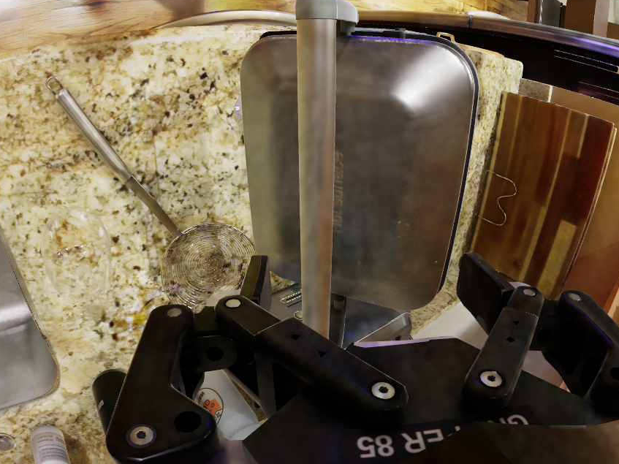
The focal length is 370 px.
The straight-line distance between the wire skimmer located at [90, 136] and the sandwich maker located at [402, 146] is 32 centimetres.
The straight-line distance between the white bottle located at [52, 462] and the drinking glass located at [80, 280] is 32 centimetres.
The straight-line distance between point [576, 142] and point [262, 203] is 80 centimetres.
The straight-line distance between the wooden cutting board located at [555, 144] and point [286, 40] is 80 centimetres.
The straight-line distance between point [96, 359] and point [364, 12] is 152 centimetres.
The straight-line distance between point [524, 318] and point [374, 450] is 6 centimetres.
